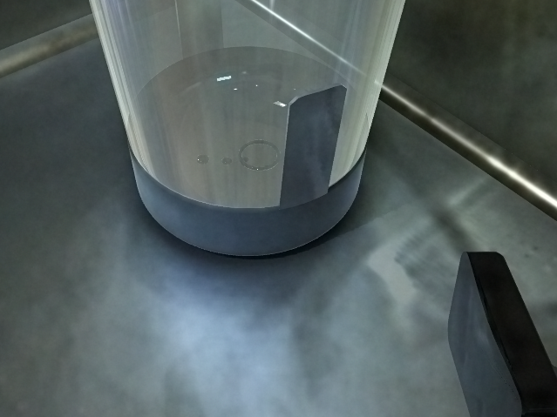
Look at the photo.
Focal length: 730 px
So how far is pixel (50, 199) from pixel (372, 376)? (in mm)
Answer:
roughly 117 mm
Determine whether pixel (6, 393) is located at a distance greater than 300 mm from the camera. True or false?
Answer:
false
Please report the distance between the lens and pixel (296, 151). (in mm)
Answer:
roughly 185 mm
